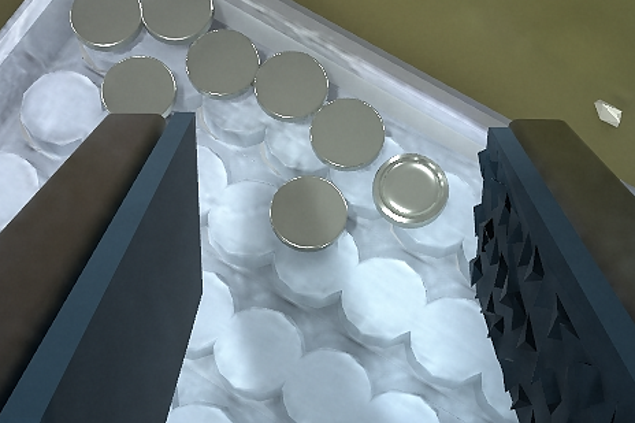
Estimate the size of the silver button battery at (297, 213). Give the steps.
Actual span ≈ 1.1 cm
Endpoints: (269, 213), (347, 213)
Span in the image = 347 - 269 = 78 px
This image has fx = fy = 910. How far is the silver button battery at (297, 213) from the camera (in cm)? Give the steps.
Distance from the camera = focal length * actual span / span in the image = 910 * 1.1 / 78 = 12.8 cm
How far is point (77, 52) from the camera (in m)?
0.148
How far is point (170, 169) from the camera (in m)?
0.076
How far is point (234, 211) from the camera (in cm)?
13.7
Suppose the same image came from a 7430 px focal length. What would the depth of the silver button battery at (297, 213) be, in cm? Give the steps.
Distance from the camera = focal length * actual span / span in the image = 7430 * 1.1 / 78 = 104.8 cm
